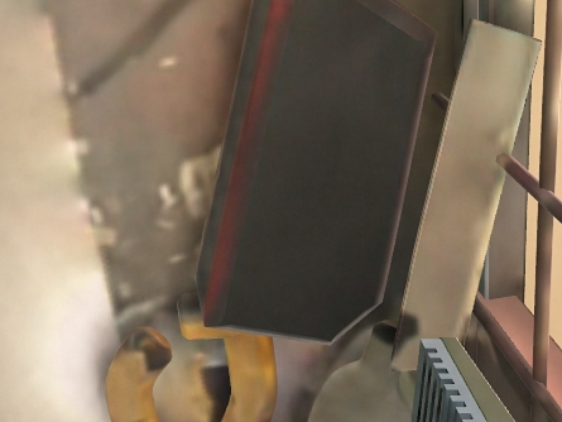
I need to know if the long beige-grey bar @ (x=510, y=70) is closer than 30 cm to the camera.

Yes.

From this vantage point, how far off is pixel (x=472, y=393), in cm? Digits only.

17.7

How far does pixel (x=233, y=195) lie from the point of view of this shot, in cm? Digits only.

26.0

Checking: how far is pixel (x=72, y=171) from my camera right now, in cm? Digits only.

28.4

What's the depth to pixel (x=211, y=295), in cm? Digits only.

27.1

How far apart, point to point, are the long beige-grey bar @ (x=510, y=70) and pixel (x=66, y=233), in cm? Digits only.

13.4

